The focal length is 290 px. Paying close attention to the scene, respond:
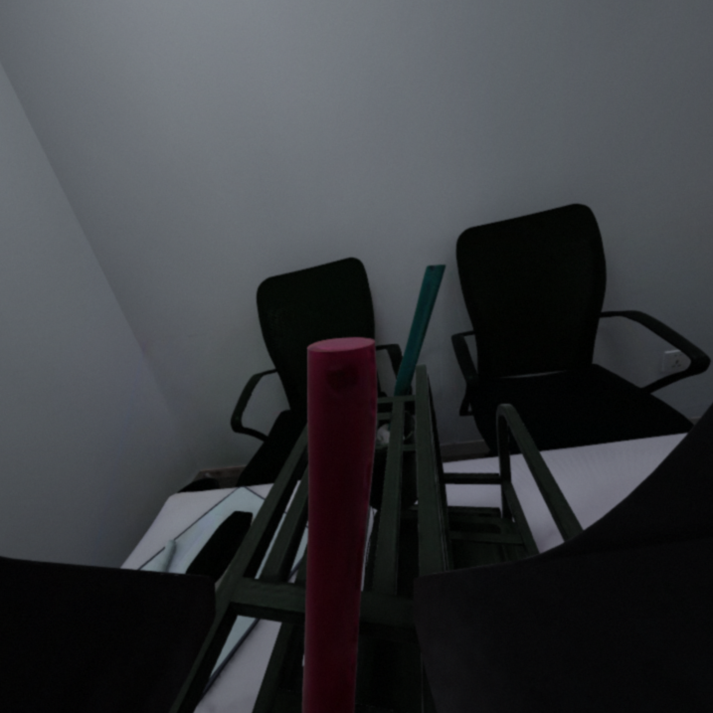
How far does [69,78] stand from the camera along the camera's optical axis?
1.008 m

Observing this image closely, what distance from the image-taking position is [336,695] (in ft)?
0.316

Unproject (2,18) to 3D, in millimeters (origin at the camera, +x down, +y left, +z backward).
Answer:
(-1194, 1252, -955)

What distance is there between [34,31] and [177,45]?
532 millimetres

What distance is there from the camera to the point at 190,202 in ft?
3.740

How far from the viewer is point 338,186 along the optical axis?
3.546ft

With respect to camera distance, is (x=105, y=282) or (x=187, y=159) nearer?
(x=187, y=159)

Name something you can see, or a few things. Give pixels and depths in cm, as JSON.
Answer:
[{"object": "utensil", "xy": [336, 523], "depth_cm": 9.3}]

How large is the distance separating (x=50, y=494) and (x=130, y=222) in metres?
1.074

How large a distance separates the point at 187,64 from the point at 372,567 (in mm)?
1540

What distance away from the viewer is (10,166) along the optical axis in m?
0.993

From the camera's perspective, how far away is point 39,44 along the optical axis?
976 millimetres

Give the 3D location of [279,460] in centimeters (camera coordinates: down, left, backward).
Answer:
(36.2, 27.3, -101.2)

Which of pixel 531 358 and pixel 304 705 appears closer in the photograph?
pixel 304 705

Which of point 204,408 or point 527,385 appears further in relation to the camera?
point 204,408

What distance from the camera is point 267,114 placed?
39.77 inches

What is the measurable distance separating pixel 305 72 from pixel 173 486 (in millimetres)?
1894

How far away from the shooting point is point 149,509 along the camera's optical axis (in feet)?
4.402
